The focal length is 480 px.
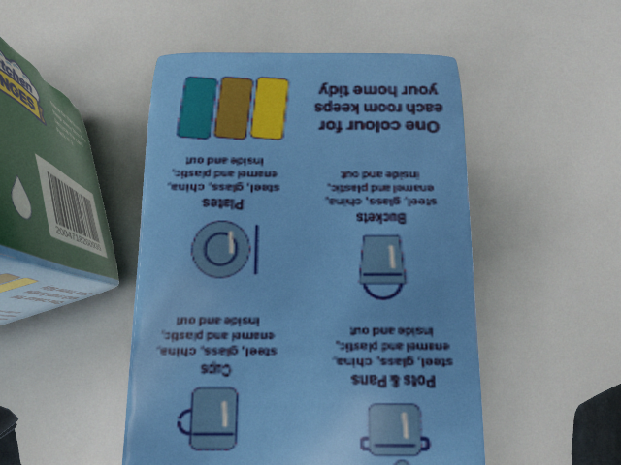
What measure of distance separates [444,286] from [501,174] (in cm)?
9.0

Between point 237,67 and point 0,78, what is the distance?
0.210 ft

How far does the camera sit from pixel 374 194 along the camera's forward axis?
103 mm

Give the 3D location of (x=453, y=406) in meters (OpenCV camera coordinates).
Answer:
(0.028, 0.034, 0.094)

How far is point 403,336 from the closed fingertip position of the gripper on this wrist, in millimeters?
30

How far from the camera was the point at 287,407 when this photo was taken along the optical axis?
94 millimetres

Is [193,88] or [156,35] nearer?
[193,88]

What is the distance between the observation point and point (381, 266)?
0.326 feet

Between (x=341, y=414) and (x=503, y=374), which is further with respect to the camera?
(x=503, y=374)

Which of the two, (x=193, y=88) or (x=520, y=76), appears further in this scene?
(x=520, y=76)

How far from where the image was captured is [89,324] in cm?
16.2

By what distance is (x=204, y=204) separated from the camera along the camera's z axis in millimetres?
102

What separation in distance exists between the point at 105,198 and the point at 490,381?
0.146 m

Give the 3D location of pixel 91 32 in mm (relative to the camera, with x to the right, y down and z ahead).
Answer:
(-84, -77, 186)

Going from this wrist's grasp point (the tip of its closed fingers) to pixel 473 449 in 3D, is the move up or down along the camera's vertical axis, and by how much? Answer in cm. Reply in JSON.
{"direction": "down", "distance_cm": 1.7}

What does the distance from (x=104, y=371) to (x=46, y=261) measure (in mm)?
56

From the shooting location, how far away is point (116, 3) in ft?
0.619

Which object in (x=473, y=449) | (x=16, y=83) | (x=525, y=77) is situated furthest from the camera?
(x=525, y=77)

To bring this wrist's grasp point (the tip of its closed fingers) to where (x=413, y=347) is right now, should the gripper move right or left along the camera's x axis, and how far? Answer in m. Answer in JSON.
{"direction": "right", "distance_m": 0.022}

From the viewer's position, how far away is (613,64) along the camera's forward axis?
0.596 ft

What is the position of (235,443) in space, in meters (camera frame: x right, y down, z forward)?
(-0.014, 0.041, 0.093)

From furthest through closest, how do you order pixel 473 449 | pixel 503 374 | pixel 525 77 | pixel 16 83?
pixel 525 77 > pixel 503 374 > pixel 16 83 > pixel 473 449

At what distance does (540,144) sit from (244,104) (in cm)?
12.0

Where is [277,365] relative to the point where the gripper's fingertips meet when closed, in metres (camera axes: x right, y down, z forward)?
(-0.005, 0.002, 0.022)

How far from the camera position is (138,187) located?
17.2 centimetres

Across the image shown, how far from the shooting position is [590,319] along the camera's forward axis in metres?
0.161
